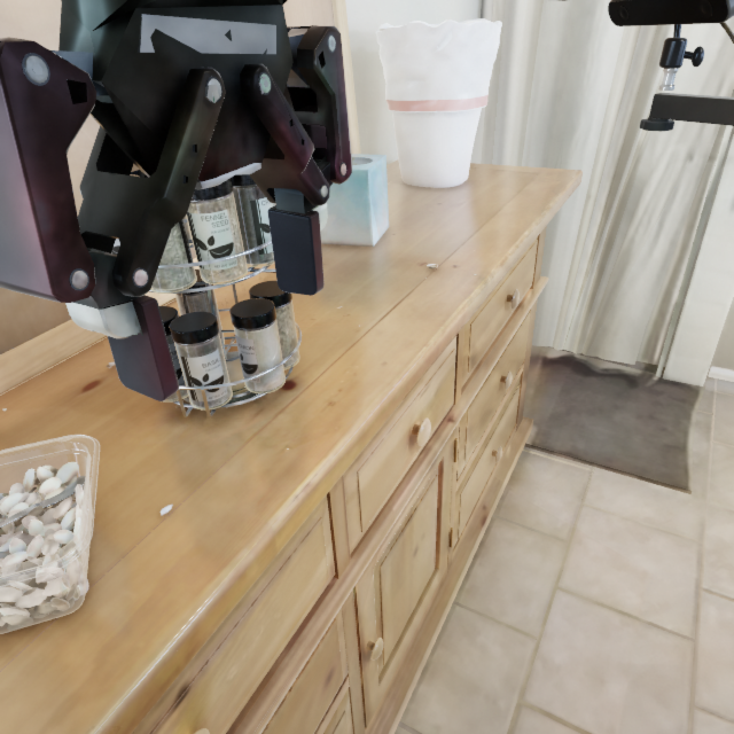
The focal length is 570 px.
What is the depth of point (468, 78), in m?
1.17
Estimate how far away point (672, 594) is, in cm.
137.8
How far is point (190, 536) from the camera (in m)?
0.46
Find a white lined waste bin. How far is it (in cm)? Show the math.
Pixel: (442, 130)
Endpoints: (439, 24), (445, 187)
Size in the image = √((445 - 439)² + (187 - 24)²) = 163 px
Actual size ≈ 32.3 cm
Depth = focal length · actual size / size in the image = 570 · 32.3 / 163 = 113.0 cm
